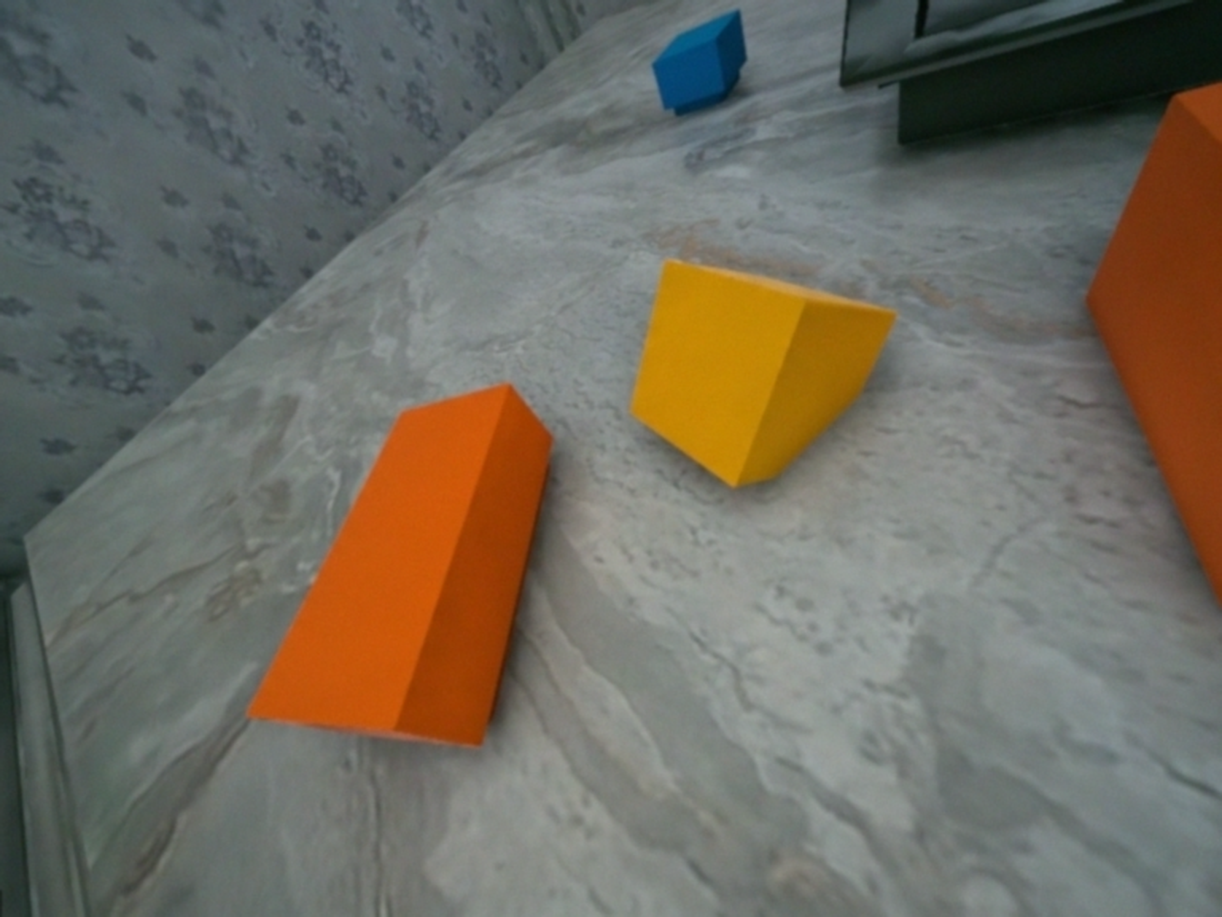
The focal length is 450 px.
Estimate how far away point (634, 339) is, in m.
0.128
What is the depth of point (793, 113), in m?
0.172
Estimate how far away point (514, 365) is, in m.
0.146
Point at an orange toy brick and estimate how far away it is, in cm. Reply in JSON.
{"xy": [408, 640], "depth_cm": 6.5}
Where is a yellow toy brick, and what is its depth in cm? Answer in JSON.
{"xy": [702, 354], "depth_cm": 7.9}
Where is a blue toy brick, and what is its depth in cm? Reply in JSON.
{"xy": [702, 51], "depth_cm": 19.3}
